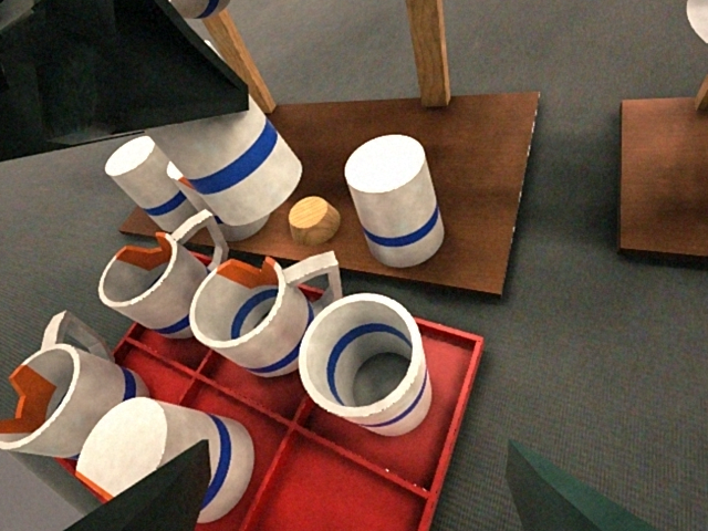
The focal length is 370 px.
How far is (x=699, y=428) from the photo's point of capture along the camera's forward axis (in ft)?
0.525

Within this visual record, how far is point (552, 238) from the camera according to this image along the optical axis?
0.229 meters

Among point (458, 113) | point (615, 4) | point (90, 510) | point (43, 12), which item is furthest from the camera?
point (615, 4)

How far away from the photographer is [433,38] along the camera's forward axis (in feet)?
0.891

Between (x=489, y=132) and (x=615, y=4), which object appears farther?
(x=615, y=4)

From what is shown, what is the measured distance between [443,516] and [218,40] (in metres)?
0.401

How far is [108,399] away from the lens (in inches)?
8.30

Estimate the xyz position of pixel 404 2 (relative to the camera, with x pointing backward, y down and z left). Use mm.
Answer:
(-465, -333, -64)

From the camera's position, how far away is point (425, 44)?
0.911 feet

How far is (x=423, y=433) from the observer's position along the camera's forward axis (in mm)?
186

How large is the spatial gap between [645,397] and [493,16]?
0.391m

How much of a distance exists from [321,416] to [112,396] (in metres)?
0.122

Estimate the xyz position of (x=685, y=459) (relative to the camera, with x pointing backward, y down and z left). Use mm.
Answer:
(-156, 82, -140)

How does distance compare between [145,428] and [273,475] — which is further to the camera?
[273,475]

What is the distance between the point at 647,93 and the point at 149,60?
326 mm

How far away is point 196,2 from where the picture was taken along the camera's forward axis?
0.240 metres

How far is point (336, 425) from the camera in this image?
0.201 meters

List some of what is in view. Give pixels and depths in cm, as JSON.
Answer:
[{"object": "cup", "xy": [163, 302], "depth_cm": 22.5}, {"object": "tumbler", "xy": [245, 190], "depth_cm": 16.8}]
